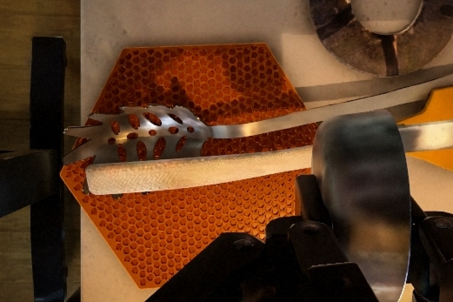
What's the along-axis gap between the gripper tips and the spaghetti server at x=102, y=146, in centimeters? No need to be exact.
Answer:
Roughly 15 cm ahead of the tips.
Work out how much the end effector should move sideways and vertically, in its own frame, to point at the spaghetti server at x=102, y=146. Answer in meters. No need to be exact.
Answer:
Shift 0.13 m left and 0.03 m down.
